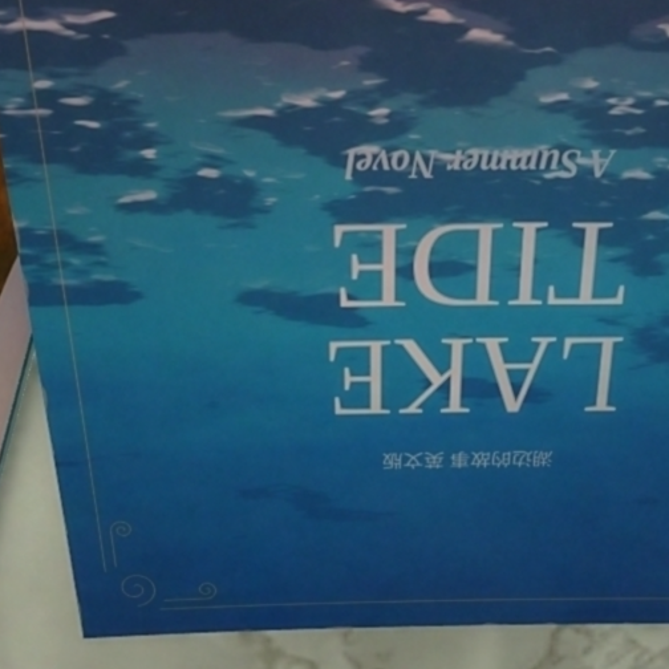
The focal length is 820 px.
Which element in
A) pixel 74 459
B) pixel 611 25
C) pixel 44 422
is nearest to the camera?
pixel 611 25

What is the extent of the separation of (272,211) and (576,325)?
0.178 ft

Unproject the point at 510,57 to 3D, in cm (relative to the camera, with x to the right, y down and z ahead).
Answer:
(2.7, -4.2, 12.2)

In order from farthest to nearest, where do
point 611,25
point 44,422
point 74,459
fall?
point 44,422
point 74,459
point 611,25

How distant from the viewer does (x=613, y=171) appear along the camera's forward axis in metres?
0.127

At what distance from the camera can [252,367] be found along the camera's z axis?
0.140m

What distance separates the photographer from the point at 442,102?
0.124 m

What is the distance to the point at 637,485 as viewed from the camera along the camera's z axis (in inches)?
5.78

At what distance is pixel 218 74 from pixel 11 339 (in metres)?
0.080

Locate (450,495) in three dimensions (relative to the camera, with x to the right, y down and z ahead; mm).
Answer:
(21, 30, 149)

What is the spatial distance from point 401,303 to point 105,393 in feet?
0.171

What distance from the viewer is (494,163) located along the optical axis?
127 mm

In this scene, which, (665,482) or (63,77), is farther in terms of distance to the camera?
(665,482)

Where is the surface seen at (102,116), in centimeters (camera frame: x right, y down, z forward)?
(-3.4, -3.2, 12.4)

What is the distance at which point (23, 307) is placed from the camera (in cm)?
16.9

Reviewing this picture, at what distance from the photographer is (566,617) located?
0.158m

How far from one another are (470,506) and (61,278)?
8.1 centimetres

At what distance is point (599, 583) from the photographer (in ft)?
0.508

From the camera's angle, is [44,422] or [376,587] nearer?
[376,587]

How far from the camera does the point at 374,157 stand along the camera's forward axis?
127 mm

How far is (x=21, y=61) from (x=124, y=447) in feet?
0.211

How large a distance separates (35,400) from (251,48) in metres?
0.097

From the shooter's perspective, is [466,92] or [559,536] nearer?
[466,92]
